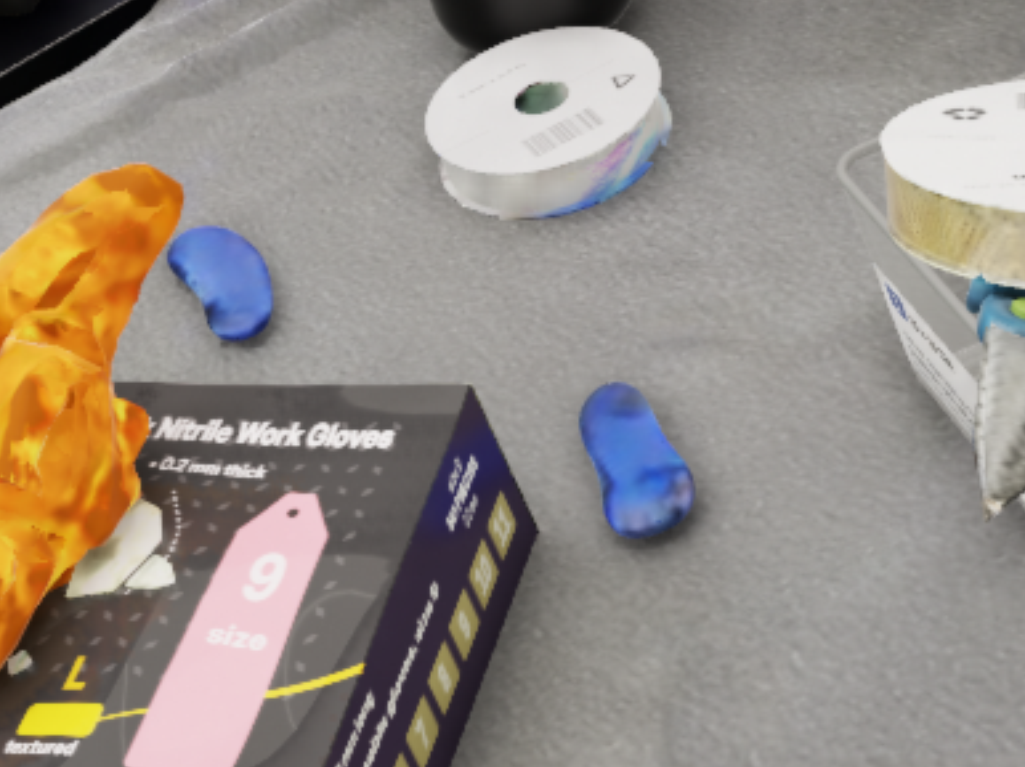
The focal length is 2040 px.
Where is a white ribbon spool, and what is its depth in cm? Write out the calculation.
Pixel: (532, 147)
Edge pixels: (441, 159), (661, 86)
Size in pixels = sqrt((661 - 441)**2 + (159 - 86)**2) = 232 px
True size ~ 7.7 cm
Distance from the camera = focal length * true size / size in pixels = 2040 * 7.7 / 232 = 67.7 cm
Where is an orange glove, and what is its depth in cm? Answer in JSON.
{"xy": [9, 476], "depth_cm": 49.1}
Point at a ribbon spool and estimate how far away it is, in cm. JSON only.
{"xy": [994, 216], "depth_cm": 46.2}
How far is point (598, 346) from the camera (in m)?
0.620
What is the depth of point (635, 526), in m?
0.548
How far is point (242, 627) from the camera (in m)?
0.486
